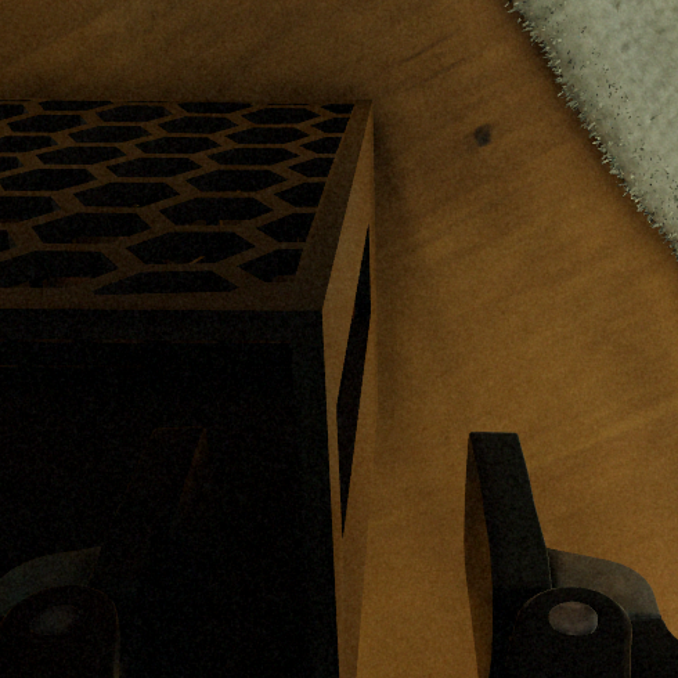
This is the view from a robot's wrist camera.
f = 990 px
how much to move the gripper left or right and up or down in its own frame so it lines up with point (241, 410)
The sideways and vertical offset from the gripper's axis to point (241, 410) is 3.0 centimetres to the left and 3.5 centimetres down.
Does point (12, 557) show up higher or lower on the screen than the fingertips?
Point (12, 557) is lower in the picture.
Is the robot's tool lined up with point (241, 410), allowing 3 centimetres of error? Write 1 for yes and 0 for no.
0
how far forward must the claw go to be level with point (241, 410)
Along where the gripper points, the separation between its tips and point (241, 410) is 8.7 centimetres.
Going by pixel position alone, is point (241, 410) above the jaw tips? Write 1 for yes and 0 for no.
1.
